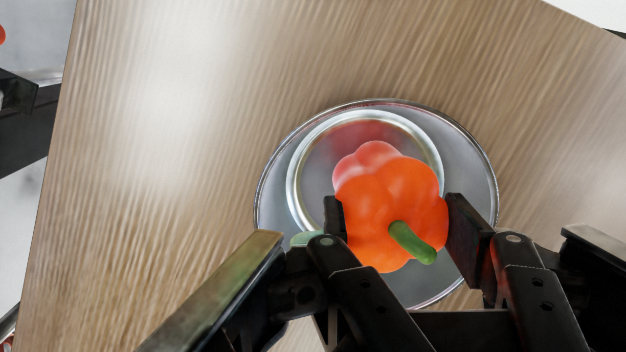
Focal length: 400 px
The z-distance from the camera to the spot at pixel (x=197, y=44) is 21.5 cm.
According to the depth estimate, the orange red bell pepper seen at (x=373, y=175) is 15.7 cm from the camera.
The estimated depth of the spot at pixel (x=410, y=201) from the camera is 15.3 cm.
